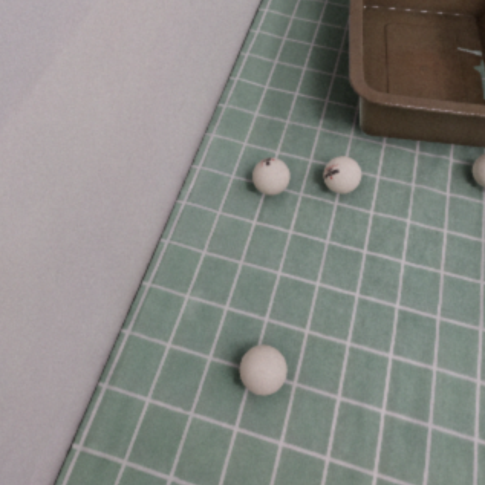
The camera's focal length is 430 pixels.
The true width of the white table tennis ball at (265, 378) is 1.5 inches.
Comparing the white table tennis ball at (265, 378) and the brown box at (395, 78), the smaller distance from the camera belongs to the white table tennis ball.
